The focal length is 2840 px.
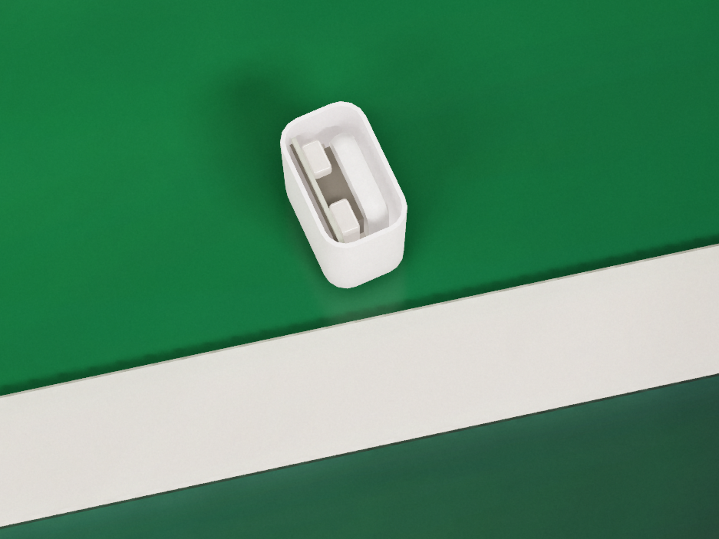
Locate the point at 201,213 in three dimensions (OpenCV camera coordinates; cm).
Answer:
(-4.9, -1.8, 88.9)

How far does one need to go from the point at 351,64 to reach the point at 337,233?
81 mm

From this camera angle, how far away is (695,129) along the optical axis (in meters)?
0.897

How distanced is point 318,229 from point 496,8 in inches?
4.50

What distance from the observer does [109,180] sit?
892 mm

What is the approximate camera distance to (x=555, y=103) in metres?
0.899

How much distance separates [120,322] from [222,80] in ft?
0.281

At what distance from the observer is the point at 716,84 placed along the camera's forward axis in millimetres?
901

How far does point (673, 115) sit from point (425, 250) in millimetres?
90

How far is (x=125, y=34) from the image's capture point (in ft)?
2.975

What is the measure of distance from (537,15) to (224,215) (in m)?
0.120

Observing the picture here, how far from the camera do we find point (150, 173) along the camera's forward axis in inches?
35.16

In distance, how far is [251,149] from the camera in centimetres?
89.5

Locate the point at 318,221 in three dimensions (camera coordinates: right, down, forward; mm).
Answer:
(-12, -14, 840)

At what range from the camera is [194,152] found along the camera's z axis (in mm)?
895

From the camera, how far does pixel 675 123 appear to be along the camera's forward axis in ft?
2.944

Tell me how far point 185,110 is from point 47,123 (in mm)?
44

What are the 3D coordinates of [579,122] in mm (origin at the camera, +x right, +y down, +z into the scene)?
(70, -46, 898)
